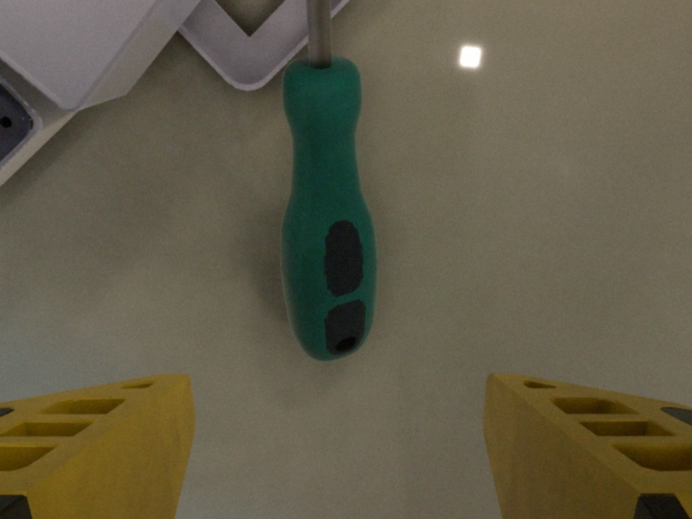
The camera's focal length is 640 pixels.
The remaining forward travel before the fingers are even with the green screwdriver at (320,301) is 5.9 centimetres.
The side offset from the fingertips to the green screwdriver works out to 0.6 centimetres to the left.
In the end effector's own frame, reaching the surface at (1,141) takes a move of 8.9 centimetres to the left, 4.0 centimetres up and 5.7 centimetres forward.
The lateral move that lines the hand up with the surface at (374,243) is 1.0 centimetres to the right.
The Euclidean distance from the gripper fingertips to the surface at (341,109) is 6.8 centimetres.
